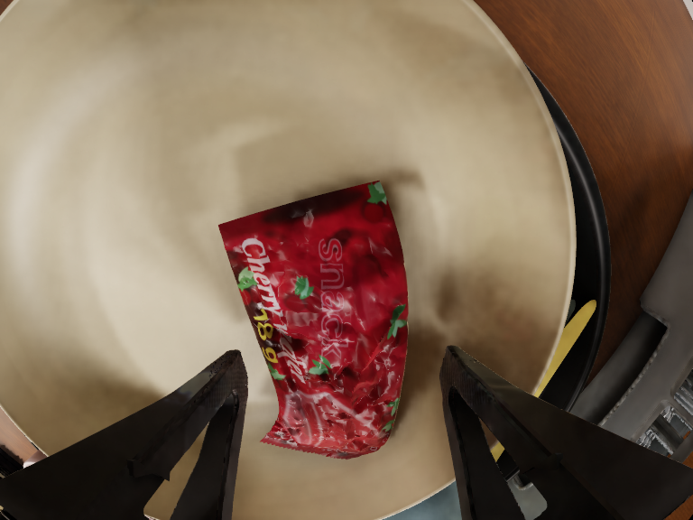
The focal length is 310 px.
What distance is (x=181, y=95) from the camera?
0.245 feet

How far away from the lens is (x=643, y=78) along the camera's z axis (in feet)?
0.305

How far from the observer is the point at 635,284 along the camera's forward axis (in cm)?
14.1

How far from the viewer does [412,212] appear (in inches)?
3.73

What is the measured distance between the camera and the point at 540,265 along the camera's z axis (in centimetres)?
6.8

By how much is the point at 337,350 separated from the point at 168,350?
2.84 inches

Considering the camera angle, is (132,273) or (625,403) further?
(625,403)

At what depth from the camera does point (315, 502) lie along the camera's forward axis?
10.6cm

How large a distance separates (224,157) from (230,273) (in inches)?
1.50

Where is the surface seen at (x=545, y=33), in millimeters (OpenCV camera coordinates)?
(83, -94, 85)

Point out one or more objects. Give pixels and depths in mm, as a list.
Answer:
- red crumpled wrapper [355,340]: 86 mm

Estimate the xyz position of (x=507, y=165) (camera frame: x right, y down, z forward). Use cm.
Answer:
(3.8, -2.2, 6.4)

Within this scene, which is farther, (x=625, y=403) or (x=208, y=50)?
(x=625, y=403)

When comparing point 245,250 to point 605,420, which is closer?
point 245,250

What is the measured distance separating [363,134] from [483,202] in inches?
1.55

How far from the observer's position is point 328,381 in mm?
90

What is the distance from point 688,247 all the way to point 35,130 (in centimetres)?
34.9

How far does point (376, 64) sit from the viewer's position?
0.220ft
